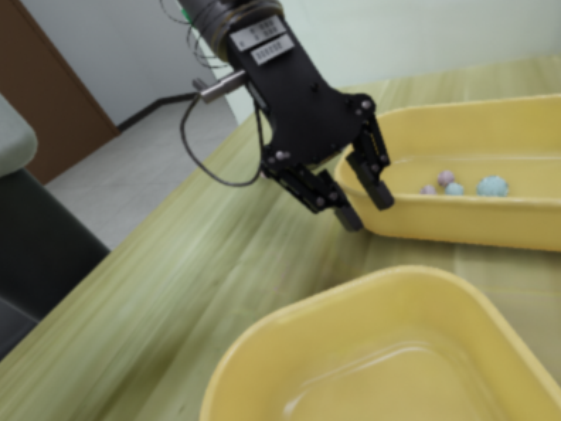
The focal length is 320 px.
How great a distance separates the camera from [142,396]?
0.941 feet

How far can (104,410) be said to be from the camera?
11.49 inches

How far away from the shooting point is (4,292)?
487 millimetres

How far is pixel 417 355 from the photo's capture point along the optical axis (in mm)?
211

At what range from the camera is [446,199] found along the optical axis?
22.4 cm

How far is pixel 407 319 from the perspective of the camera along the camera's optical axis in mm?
216

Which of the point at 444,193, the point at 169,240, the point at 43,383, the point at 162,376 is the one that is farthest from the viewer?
the point at 169,240

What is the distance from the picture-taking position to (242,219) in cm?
43.0

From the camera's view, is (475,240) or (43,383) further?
(43,383)

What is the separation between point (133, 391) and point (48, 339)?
153 mm

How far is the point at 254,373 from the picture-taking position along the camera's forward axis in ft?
0.697

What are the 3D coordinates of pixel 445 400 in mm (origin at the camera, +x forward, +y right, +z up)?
(184, 104, -119)

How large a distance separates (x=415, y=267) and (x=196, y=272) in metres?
0.260

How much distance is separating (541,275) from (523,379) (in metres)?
0.123

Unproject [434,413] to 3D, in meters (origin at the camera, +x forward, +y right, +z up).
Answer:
(0.182, 0.095, -0.125)

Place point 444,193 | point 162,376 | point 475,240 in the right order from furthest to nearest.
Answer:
1. point 444,193
2. point 162,376
3. point 475,240

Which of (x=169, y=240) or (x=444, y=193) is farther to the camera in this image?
(x=169, y=240)

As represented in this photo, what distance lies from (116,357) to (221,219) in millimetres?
186

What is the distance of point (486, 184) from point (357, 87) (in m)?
0.441

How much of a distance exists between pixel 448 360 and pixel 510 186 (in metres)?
0.197

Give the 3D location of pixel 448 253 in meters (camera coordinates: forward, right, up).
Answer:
(0.265, 0.152, -0.038)

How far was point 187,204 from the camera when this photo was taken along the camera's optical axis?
51.3cm
